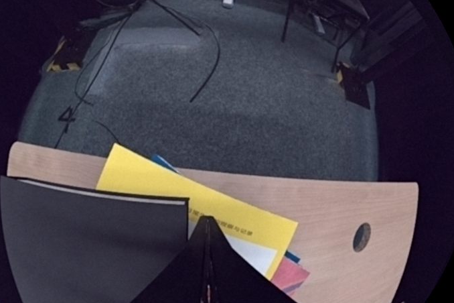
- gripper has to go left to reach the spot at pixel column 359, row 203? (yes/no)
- No
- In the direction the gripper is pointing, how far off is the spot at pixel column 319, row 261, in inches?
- 1.2 inches
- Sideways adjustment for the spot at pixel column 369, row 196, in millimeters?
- 247 millimeters right
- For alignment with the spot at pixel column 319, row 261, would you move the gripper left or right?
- Right
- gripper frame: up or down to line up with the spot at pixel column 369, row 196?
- Down
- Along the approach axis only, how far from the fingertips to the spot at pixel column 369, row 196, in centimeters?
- 7.2 centimeters
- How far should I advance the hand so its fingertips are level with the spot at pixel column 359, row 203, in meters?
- 0.068 meters
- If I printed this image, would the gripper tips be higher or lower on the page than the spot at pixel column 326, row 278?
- Higher
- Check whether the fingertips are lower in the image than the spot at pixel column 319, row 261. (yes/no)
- No
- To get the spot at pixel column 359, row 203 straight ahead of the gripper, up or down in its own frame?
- Down
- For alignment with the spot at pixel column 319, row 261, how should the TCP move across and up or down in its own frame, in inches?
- 5.7 inches right, then 5.0 inches down
